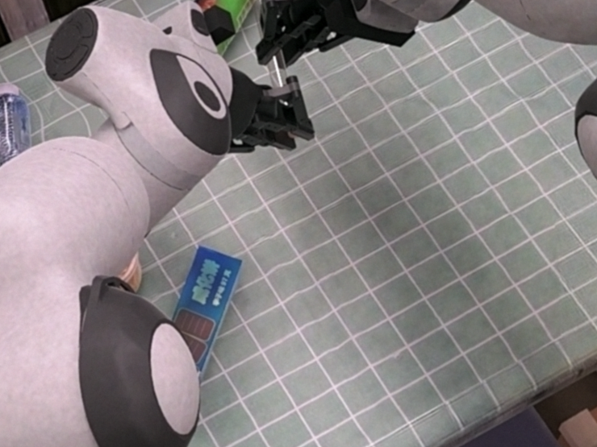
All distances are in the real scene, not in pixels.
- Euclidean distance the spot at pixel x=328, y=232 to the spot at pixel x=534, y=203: 0.24 m
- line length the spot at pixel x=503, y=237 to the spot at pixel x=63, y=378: 0.86 m
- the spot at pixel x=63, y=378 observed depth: 0.77 m
